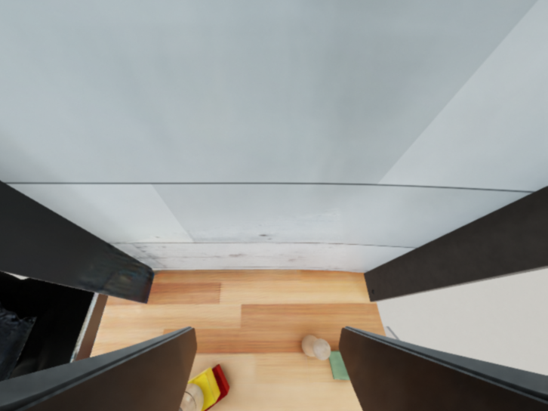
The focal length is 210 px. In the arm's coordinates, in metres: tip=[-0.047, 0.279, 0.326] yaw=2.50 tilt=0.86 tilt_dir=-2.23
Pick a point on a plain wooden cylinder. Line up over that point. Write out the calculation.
Plain wooden cylinder: at (191, 387)
Where the gripper would land: (257, 328)
Gap right in the picture: about -0.065 m
Gap up in the picture: about -0.048 m
Picture right, in the arm's axes = (cos(yaw), sin(yaw)) = (cos(2.50), sin(2.50)) = (-0.801, 0.598)
Picture up, in the arm's axes = (-sin(yaw), cos(yaw)) = (-0.598, -0.801)
Move = gap right * picture right + gap up * picture up = -0.065 * (-0.801, 0.598) + (-0.048) * (-0.598, -0.801) = (0.081, 0.000) m
Goal = tip + move = (-0.047, 0.279) + (0.081, 0.000) = (0.034, 0.279) m
Length of the move = sqrt(0.081^2 + 0.000^2) = 0.081 m
Lined up to begin with (within 0.02 m)? 0.081 >= 0.02, so no
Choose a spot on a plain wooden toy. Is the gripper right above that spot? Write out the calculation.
Plain wooden toy: at (322, 347)
Where the gripper would land: (257, 328)
Gap right in the picture: about 0.071 m
Gap up in the picture: about -0.018 m
Picture right, in the arm's axes = (cos(yaw), sin(yaw)) = (cos(2.50), sin(2.50)) = (-0.801, 0.598)
Picture up, in the arm's axes = (-sin(yaw), cos(yaw)) = (-0.598, -0.801)
Move = gap right * picture right + gap up * picture up = 0.071 * (-0.801, 0.598) + (-0.018) * (-0.598, -0.801) = (-0.046, 0.057) m
Goal = tip + move = (-0.047, 0.279) + (-0.046, 0.057) = (-0.093, 0.336) m
Length of the move = sqrt((-0.046)^2 + 0.057^2) = 0.073 m
Lined up (within 0.02 m)? 0.073 >= 0.02, so no
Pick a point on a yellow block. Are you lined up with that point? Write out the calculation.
Yellow block: at (209, 394)
Where the gripper would land: (257, 328)
Gap right in the picture: about -0.049 m
Gap up in the picture: about -0.057 m
Picture right, in the arm's axes = (cos(yaw), sin(yaw)) = (cos(2.50), sin(2.50)) = (-0.801, 0.598)
Picture up, in the arm's axes = (-sin(yaw), cos(yaw)) = (-0.598, -0.801)
Move = gap right * picture right + gap up * picture up = -0.049 * (-0.801, 0.598) + (-0.057) * (-0.598, -0.801) = (0.073, 0.016) m
Goal = tip + move = (-0.047, 0.279) + (0.073, 0.016) = (0.026, 0.295) m
Length of the move = sqrt(0.073^2 + 0.016^2) = 0.075 m
Lined up (within 0.02 m)? 0.075 >= 0.02, so no
